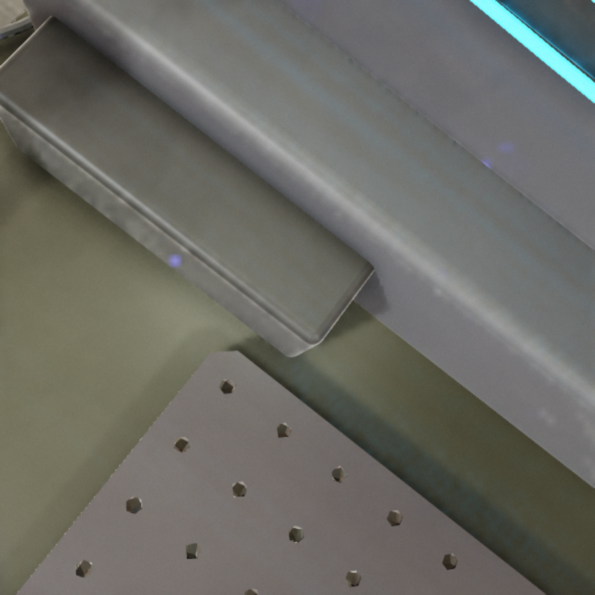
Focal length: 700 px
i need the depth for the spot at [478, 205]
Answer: ~203 millimetres.
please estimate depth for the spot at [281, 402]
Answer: ~251 millimetres.
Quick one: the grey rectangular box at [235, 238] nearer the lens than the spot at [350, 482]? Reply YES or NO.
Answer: YES.
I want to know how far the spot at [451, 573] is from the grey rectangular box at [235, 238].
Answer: ~143 millimetres.
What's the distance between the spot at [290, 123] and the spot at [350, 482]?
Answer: ~128 millimetres.
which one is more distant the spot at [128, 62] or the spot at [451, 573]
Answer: The spot at [451, 573].
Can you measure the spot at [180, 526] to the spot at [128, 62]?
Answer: ~152 millimetres.
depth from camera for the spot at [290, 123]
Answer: ~198 millimetres.
